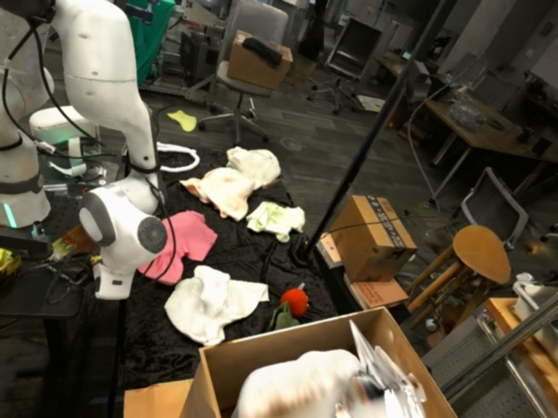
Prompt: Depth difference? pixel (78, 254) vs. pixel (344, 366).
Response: 16.2 centimetres

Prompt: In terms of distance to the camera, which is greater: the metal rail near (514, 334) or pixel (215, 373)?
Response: The metal rail near (514, 334)

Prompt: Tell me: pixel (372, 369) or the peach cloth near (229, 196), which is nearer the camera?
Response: Pixel (372, 369)

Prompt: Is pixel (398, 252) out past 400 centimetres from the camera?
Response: Nope

